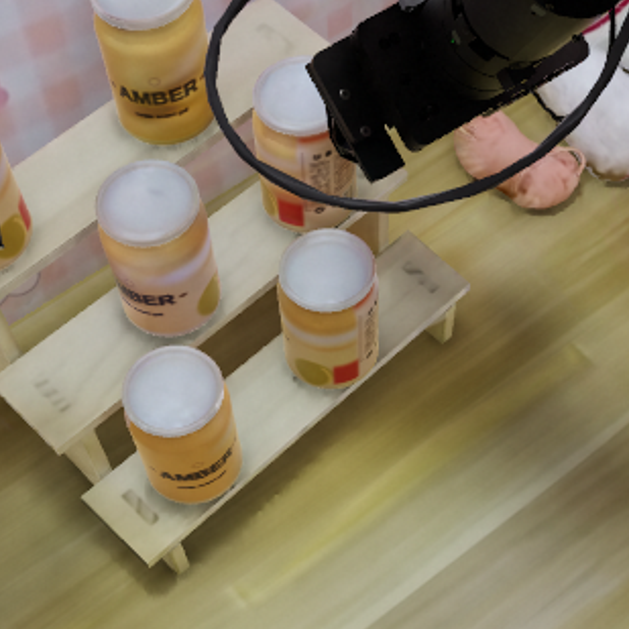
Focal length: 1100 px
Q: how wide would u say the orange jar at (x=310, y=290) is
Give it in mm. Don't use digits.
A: sixty-two millimetres
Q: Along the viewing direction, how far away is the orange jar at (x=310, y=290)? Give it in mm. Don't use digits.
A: six hundred sixty-six millimetres
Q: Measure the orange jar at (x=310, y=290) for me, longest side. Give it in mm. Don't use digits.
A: one hundred eight millimetres
